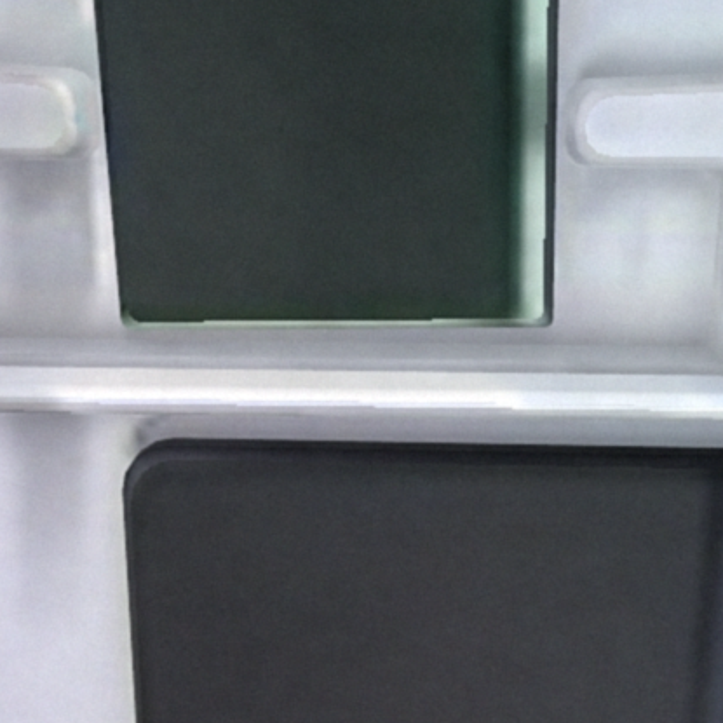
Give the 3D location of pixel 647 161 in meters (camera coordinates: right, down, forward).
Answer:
(0.027, -0.019, 0.106)

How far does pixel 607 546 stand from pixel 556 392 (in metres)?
0.020

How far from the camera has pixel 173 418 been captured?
121mm

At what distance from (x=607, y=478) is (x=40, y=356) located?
0.058 m

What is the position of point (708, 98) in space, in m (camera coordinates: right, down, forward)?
(0.032, -0.024, 0.104)

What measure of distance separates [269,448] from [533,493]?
0.028 meters

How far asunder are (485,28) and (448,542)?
5.2 cm

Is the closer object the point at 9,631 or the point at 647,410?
the point at 647,410

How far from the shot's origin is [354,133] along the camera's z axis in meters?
0.109

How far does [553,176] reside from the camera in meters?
0.109

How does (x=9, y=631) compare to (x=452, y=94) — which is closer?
(x=452, y=94)

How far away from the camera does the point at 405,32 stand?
0.349ft

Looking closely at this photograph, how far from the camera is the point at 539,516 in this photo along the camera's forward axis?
11.7 cm

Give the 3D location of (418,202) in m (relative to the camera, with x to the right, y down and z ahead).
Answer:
(0.006, -0.015, 0.110)

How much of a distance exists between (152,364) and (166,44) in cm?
3.1

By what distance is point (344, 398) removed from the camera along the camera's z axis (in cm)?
10.9

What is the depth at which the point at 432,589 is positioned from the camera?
0.394 ft

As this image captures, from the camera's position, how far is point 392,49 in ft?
0.351

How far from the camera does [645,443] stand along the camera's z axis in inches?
4.68
